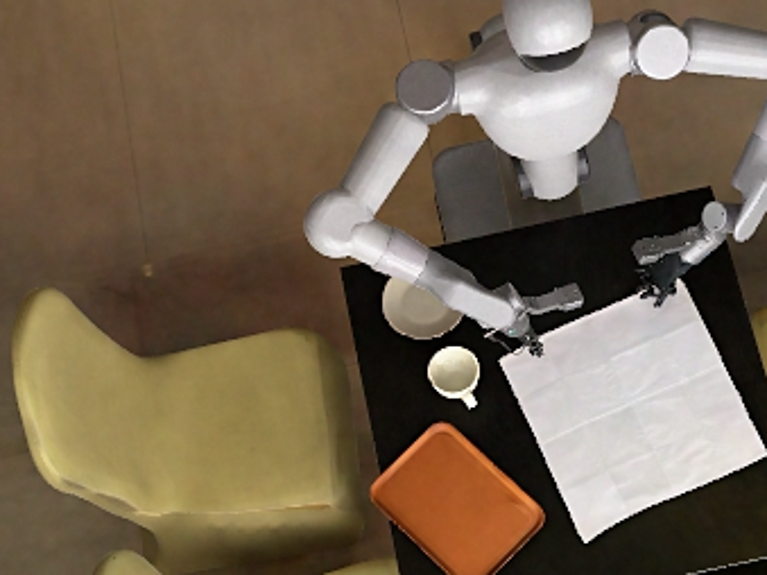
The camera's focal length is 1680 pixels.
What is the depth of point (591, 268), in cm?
349.9
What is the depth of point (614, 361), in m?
3.410
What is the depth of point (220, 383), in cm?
380.4
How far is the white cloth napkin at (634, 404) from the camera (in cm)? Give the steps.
Actual span ≈ 41.0 cm
Opposite edges: (541, 450), (723, 362)
Span in pixels = √((723 - 541)² + (450 - 362)²) = 202 px
Depth = focal length × actual span / span in pixels = 1680 × 41.0 / 202 = 341.0 cm
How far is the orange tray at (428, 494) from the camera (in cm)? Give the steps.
Actual span ≈ 30.4 cm
Opposite edges: (402, 453), (511, 557)
Span in pixels = √((511 - 402)² + (557 - 453)²) = 151 px
Depth = focal length × actual span / span in pixels = 1680 × 30.4 / 151 = 338.2 cm
